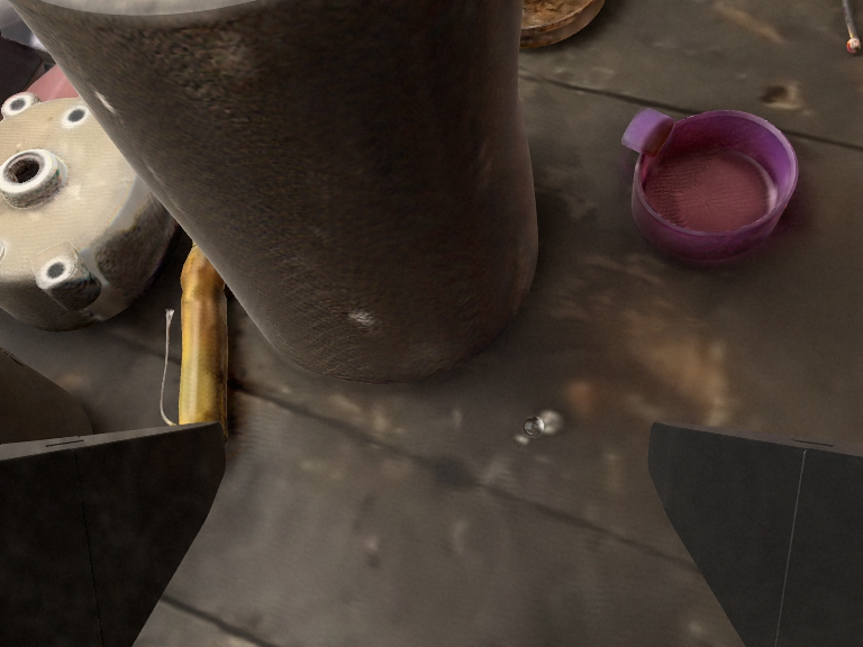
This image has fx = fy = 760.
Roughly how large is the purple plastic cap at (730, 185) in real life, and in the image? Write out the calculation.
True size ~ 5.1 cm
Edges: (633, 182), (795, 188)
Size in pixels = sqrt((795 - 633)**2 + (188 - 182)**2) = 162 px
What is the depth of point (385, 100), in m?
0.146
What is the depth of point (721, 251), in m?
0.255
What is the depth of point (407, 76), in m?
0.145
